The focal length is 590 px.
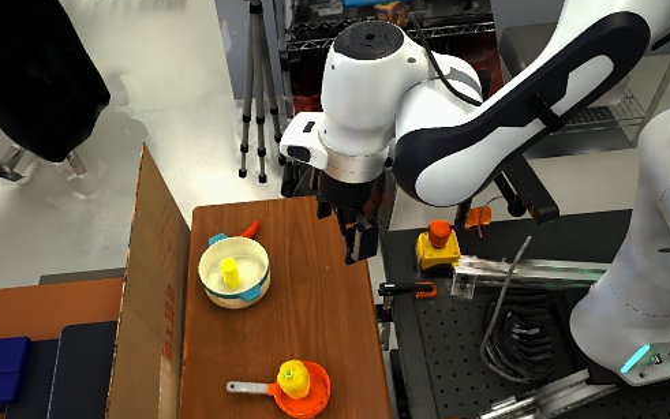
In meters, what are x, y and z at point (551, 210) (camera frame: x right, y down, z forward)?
(0.322, 0.002, 0.880)

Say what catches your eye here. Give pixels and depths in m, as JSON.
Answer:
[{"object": "yellow bell pepper", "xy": [295, 378], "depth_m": 0.882}, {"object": "white pot", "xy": [249, 250], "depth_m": 1.080}, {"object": "black cable", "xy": [532, 370], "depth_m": 0.921}, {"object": "orange pan", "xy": [313, 404], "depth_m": 0.911}]

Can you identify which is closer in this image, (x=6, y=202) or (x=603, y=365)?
(x=603, y=365)

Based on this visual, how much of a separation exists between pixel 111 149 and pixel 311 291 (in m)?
1.434

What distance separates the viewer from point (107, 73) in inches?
98.02

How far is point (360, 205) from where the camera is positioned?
75.5cm

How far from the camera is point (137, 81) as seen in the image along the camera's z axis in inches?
96.37

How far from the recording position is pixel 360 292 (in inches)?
41.09

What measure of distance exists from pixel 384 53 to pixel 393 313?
59.5cm

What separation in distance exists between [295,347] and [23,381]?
50.5cm

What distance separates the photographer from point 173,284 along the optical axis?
42.87 inches

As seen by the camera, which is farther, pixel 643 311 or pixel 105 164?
pixel 105 164

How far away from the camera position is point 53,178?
209.9cm

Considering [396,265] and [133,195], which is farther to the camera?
[133,195]

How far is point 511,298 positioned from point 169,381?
594 millimetres

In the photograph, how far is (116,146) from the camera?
219.6 centimetres

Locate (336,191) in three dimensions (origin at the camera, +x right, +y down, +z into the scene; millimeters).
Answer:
(2, -22, 731)

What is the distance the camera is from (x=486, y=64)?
1.674 metres
